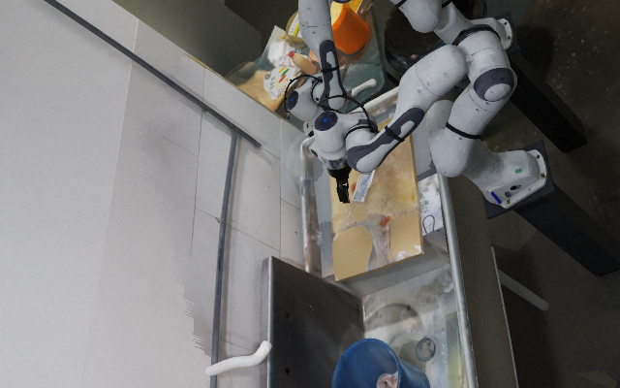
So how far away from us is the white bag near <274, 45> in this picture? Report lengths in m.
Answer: It's 3.65 m away.
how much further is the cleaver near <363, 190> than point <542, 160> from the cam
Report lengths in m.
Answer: About 0.47 m.
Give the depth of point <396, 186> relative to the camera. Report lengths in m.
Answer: Maybe 2.67 m.
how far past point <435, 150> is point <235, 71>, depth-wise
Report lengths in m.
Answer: Point <235, 71> is farther by 1.76 m.
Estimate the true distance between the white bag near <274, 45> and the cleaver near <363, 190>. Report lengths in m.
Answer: Close to 1.22 m.
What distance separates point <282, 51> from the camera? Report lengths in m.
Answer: About 3.59 m from the camera.
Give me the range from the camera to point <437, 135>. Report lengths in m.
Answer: Looks like 2.11 m.
